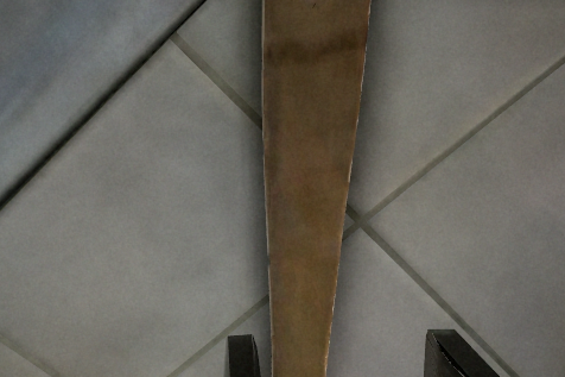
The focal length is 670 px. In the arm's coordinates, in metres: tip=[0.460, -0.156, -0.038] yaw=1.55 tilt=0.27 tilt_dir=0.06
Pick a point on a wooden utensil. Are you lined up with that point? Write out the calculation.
Wooden utensil: at (296, 81)
Going straight down, the gripper lands at: (312, 278)
Offset right in the picture ≈ -0.008 m
Offset up in the picture ≈ 0.062 m
Picture right, in the arm's axes = (cos(yaw), sin(yaw)) = (cos(1.55), sin(1.55)) = (0.021, 1.000)
Picture up, in the arm's axes = (-sin(yaw), cos(yaw)) = (-1.000, 0.021)
Move = offset right * picture right + offset up * picture up = -0.008 * (0.021, 1.000) + 0.062 * (-1.000, 0.021) = (-0.062, -0.007) m
Target = tip + move = (0.460, -0.156) + (-0.062, -0.007) = (0.398, -0.163) m
Length of the move = sqrt((-0.062)^2 + (-0.007)^2) = 0.062 m
Lined up (within 0.02 m)? 0.062 >= 0.02, so no
